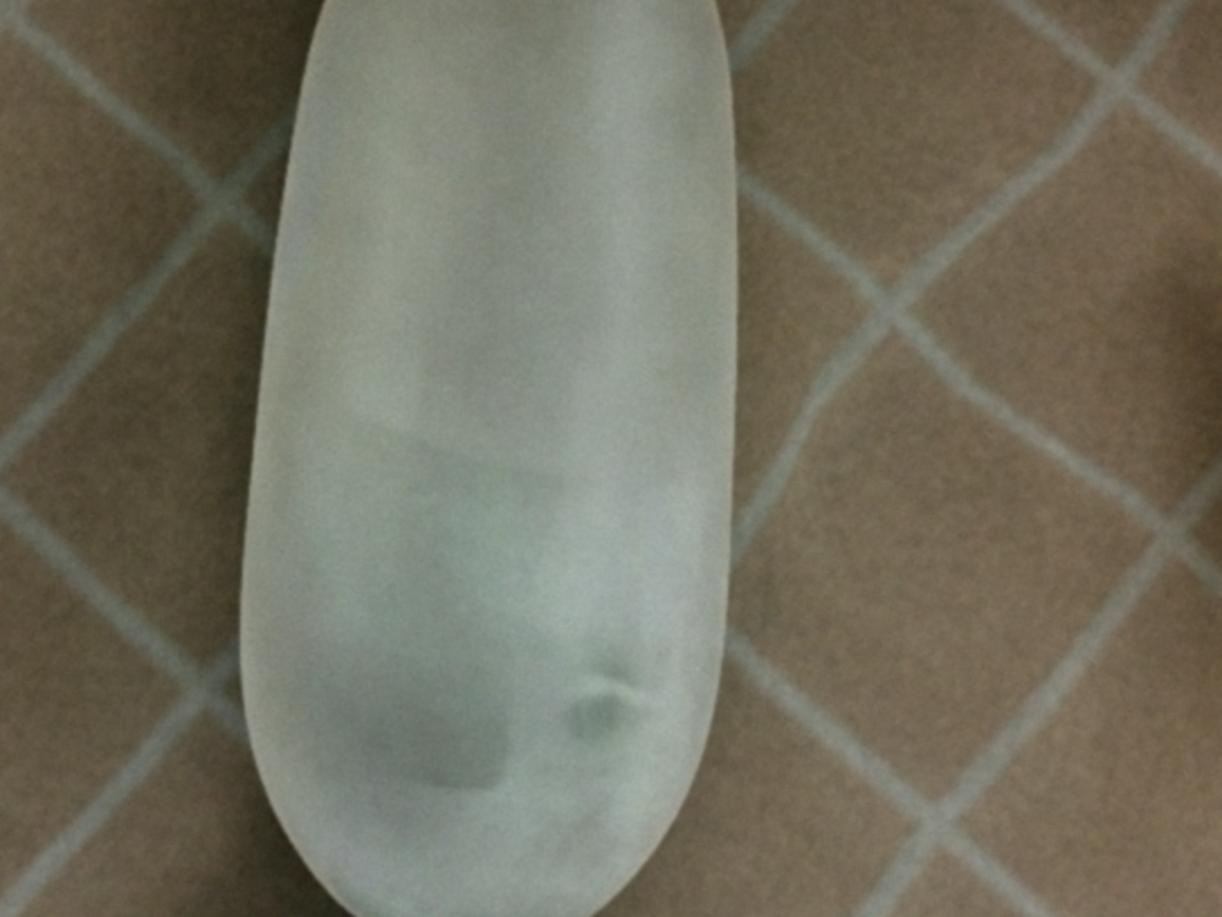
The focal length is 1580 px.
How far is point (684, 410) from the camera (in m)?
0.159
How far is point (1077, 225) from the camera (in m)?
0.209
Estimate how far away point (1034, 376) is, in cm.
20.5
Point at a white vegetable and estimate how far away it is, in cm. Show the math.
Location: (544, 77)
Edge pixels: (253, 449), (732, 466)
Apparent size = √((732 − 253)² + (466 − 449)²) = 479 px
Actual size ≈ 5.0 cm
Distance = focal length × actual size / apparent size = 1580 × 5.0 / 479 = 16.5 cm
